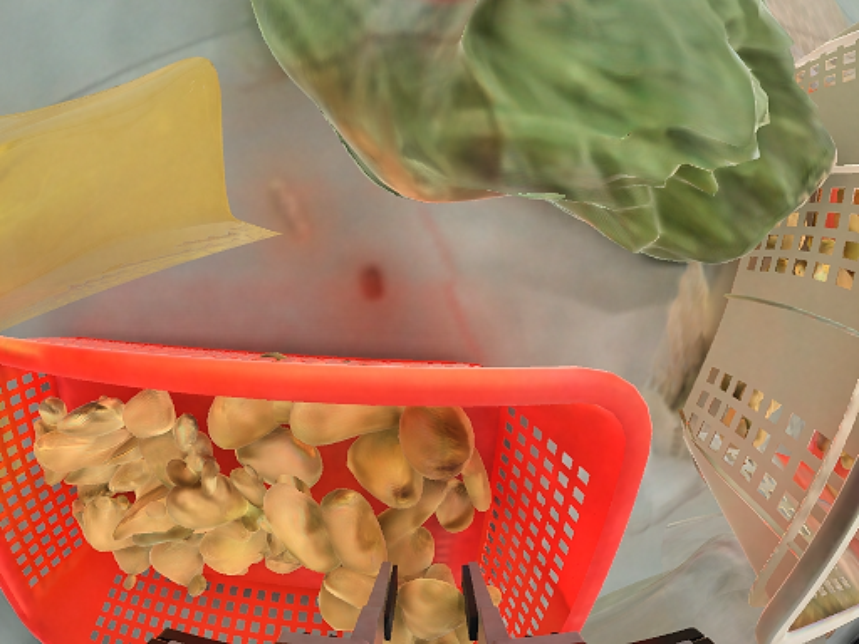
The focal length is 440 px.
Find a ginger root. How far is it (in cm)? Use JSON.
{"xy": [418, 443], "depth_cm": 19.1}
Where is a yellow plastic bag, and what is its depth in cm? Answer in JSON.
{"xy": [128, 215], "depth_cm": 13.6}
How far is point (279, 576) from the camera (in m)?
0.256
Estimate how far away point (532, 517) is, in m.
0.201
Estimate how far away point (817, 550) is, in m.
0.104
